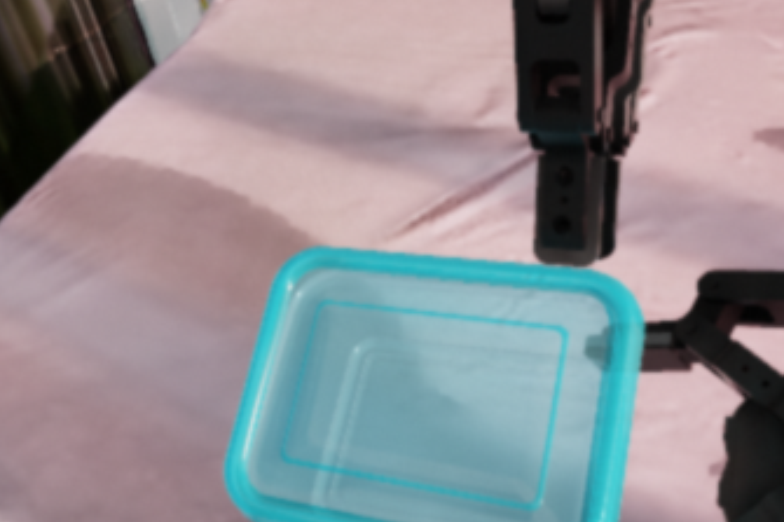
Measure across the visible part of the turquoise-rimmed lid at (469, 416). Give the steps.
Actual size ≈ 14.2 cm
Edge pixels: (243, 384), (629, 439)
Apparent size = sqrt((629 - 243)^2 + (439 - 384)^2) = 390 px
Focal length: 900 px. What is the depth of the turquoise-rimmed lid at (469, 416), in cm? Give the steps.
Depth = focal length * actual size / apparent size = 900 * 14.2 / 390 = 32.8 cm
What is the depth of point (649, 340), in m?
0.344
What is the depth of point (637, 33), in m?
0.322
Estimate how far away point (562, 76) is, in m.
0.298
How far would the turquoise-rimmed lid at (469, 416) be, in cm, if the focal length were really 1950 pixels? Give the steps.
Depth = focal length * actual size / apparent size = 1950 * 14.2 / 390 = 71.0 cm
